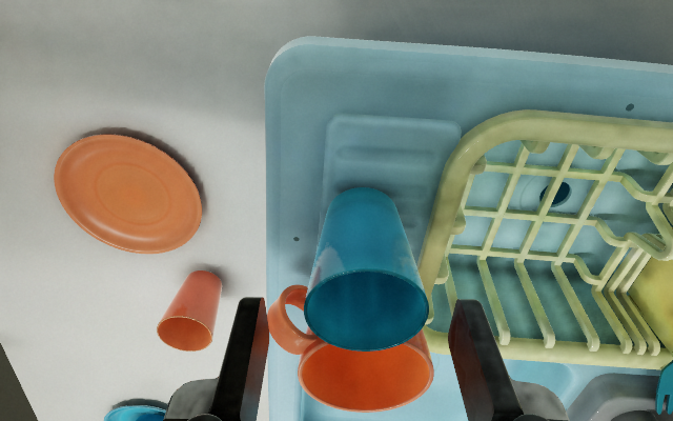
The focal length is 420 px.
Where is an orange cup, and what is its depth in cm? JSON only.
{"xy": [191, 321], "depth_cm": 34.0}
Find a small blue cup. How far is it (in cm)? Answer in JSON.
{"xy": [365, 311], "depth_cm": 16.0}
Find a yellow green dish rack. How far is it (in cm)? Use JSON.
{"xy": [616, 131], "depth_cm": 14.8}
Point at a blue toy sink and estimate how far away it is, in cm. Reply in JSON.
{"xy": [399, 148], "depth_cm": 16.1}
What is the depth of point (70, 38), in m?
0.24
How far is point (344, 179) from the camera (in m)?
0.17
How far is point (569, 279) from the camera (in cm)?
27.9
